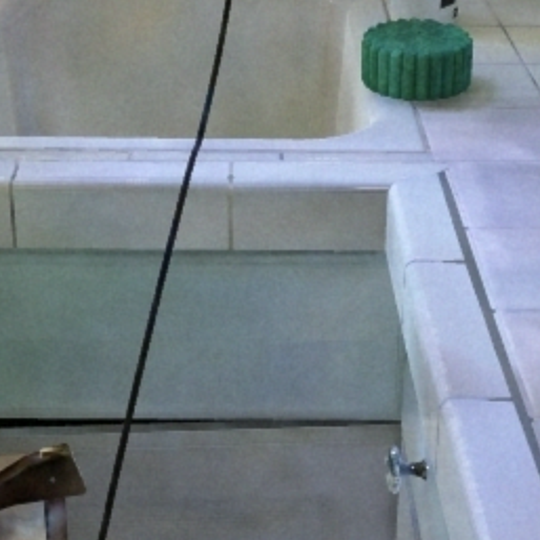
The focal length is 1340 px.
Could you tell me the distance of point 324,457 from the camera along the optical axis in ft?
3.51

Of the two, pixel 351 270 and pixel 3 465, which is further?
pixel 351 270

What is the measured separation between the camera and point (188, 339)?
102.4 centimetres

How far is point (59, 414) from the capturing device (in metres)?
1.06

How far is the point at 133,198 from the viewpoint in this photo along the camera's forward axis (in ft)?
3.14

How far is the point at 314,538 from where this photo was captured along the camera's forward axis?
111.2 centimetres

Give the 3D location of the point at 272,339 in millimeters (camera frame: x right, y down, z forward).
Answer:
(2, 52, 1024)

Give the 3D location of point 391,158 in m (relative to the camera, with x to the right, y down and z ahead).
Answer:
(0.091, -0.083, 0.994)

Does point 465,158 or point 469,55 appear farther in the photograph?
point 469,55

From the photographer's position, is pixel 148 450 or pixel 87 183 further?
pixel 148 450

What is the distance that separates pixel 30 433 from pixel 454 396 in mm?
445

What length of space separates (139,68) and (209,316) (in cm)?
50.2

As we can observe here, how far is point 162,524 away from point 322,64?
1.823ft

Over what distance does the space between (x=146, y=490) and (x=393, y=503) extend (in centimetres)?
20.0

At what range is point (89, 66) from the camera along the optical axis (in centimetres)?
143.6

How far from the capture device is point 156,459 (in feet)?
3.48

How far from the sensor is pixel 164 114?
57.45 inches
